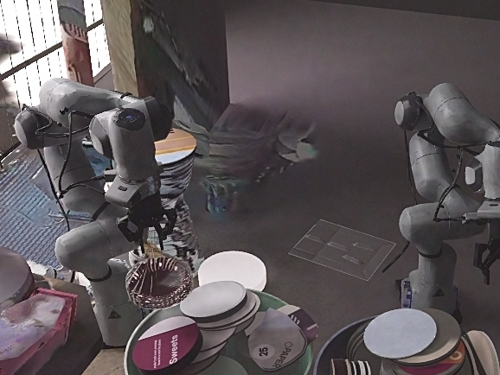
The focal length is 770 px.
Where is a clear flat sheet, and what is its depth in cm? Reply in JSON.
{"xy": [369, 254], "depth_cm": 263.7}
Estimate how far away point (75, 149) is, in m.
2.033
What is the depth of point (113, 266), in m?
2.130
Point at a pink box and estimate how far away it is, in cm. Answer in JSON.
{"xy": [49, 311], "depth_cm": 140.4}
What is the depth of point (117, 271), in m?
2.123
